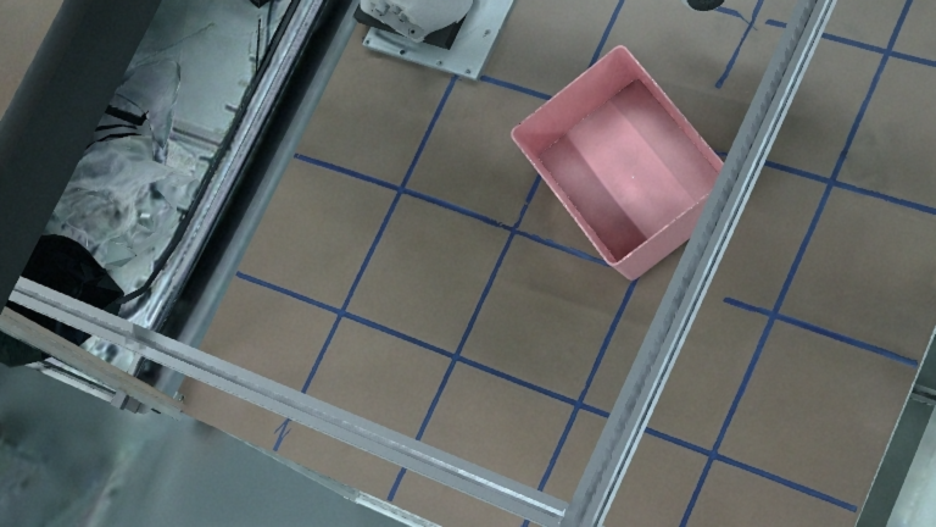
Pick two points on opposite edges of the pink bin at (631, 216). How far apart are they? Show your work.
Physical size ≈ 33.4 cm
Edges: (565, 87), (686, 240)
Size in pixels = √((686 - 565)² + (240 - 87)²) = 195 px
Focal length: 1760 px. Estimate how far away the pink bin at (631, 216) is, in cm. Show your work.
Distance = focal length × physical size / size in pixels = 1760 × 33.4 / 195 = 301.5 cm
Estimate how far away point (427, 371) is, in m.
2.951
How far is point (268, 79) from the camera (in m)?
4.198
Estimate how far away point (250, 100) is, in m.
4.169
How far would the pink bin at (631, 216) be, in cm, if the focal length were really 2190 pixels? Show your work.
Distance = focal length × physical size / size in pixels = 2190 × 33.4 / 195 = 375.1 cm
